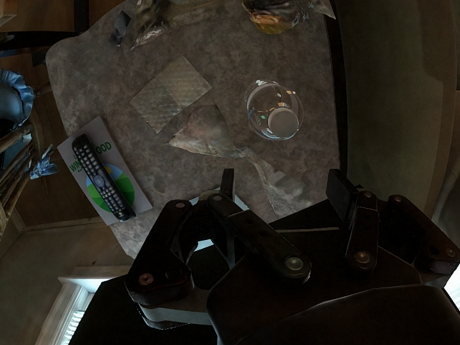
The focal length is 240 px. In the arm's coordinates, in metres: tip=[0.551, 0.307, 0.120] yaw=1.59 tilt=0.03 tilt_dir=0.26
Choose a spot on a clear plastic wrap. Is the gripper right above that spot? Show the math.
Clear plastic wrap: at (278, 190)
Spot straight below the gripper: (266, 137)
Error right in the picture ≈ 0.045 m
Error up in the picture ≈ -0.152 m
Picture right, in the arm's axes = (cos(yaw), sin(yaw)) = (cos(1.59), sin(1.59)) = (-0.019, 1.000)
Picture up, in the arm's axes = (-sin(yaw), cos(yaw)) = (-1.000, -0.019)
Move = error right × picture right + error up × picture up = 0.045 × (-0.019, 1.000) + (-0.152) × (-1.000, -0.019) = (0.151, 0.048) m
New position = tip + move = (0.551, 0.307) + (0.151, 0.048) = (0.702, 0.355) m
Length of the move = √(0.151² + 0.048²) = 0.158 m
Lined up (within 0.02 m)? 0.158 ≥ 0.02, so no
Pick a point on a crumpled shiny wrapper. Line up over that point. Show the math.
Crumpled shiny wrapper: at (268, 5)
Spot straight below the gripper: (266, 137)
Error right in the picture ≈ 0.016 m
Error up in the picture ≈ 0.176 m
Picture right, in the arm's axes = (cos(yaw), sin(yaw)) = (cos(1.59), sin(1.59)) = (-0.019, 1.000)
Picture up, in the arm's axes = (-sin(yaw), cos(yaw)) = (-1.000, -0.019)
Move = error right × picture right + error up × picture up = 0.016 × (-0.019, 1.000) + 0.176 × (-1.000, -0.019) = (-0.176, 0.013) m
New position = tip + move = (0.551, 0.307) + (-0.176, 0.013) = (0.375, 0.320) m
Length of the move = √((-0.176)² + 0.013²) = 0.176 m
Lined up to begin with (within 0.02 m)? 0.176 ≥ 0.02, so no
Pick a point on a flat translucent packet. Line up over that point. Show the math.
Flat translucent packet: at (159, 89)
Spot straight below the gripper: (266, 137)
Error right in the picture ≈ -0.166 m
Error up in the picture ≈ 0.045 m
Picture right, in the arm's axes = (cos(yaw), sin(yaw)) = (cos(1.59), sin(1.59)) = (-0.019, 1.000)
Picture up, in the arm's axes = (-sin(yaw), cos(yaw)) = (-1.000, -0.019)
Move = error right × picture right + error up × picture up = -0.166 × (-0.019, 1.000) + 0.045 × (-1.000, -0.019) = (-0.042, -0.167) m
New position = tip + move = (0.551, 0.307) + (-0.042, -0.167) = (0.509, 0.140) m
Length of the move = √((-0.042)² + (-0.167)²) = 0.172 m
Lined up to begin with (within 0.02 m)? 0.172 ≥ 0.02, so no
